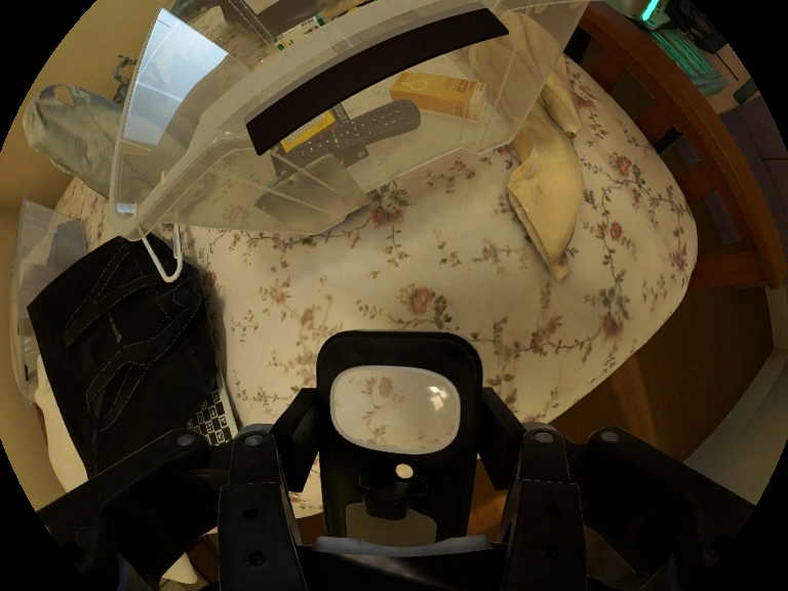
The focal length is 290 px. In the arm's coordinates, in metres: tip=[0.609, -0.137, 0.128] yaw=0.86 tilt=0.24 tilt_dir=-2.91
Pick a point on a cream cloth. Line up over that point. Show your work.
Cream cloth: pixel (549, 172)
Going straight down, the gripper lands at: (432, 343)
Gap right in the image ≈ 0.139 m
Gap up in the image ≈ 0.187 m
Image right, in the arm's axes = (cos(yaw), sin(yaw)) = (cos(0.86), sin(0.86)) = (0.652, 0.758)
Image up, in the arm's axes = (-sin(yaw), cos(yaw)) = (-0.758, 0.652)
Move = gap right × image right + gap up × image up = 0.139 × (0.652, 0.758) + 0.187 × (-0.758, 0.652) = (-0.051, 0.227) m
New position = tip + move = (0.609, -0.137) + (-0.051, 0.227) = (0.558, 0.090) m
Length of the move = √((-0.051)² + 0.227²) = 0.233 m
Already lined up (within 0.02 m)? 0.233 ≥ 0.02, so no
